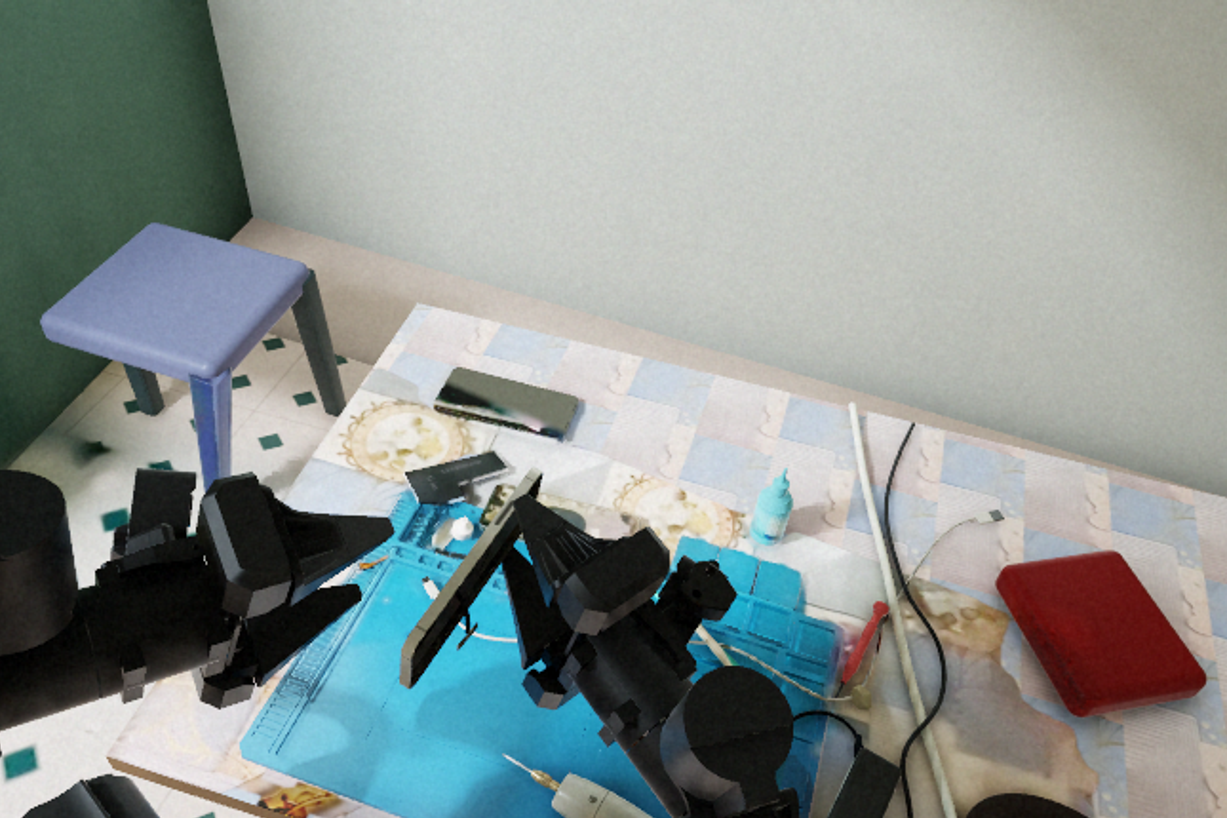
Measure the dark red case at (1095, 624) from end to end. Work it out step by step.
Physical size ≈ 14.8 cm
Edges: (1056, 557), (1144, 705)
Size in the image = √((1144 - 1056)² + (705 - 557)²) = 172 px
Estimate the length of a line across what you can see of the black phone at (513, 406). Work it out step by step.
Physical size ≈ 15.1 cm
Edges: (441, 388), (572, 422)
Size in the image = √((572 - 441)² + (422 - 388)²) = 135 px
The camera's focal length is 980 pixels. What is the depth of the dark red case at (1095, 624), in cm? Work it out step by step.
Depth = focal length × physical size / size in the image = 980 × 14.8 / 172 = 84.3 cm
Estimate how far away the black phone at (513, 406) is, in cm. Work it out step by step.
Depth = focal length × physical size / size in the image = 980 × 15.1 / 135 = 109.6 cm
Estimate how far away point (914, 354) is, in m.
2.205
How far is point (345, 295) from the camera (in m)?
2.383
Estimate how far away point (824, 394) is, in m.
2.303
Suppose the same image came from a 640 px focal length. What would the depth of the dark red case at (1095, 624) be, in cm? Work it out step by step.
Depth = focal length × physical size / size in the image = 640 × 14.8 / 172 = 55.1 cm
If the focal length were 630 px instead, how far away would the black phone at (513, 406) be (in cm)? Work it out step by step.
Depth = focal length × physical size / size in the image = 630 × 15.1 / 135 = 70.5 cm
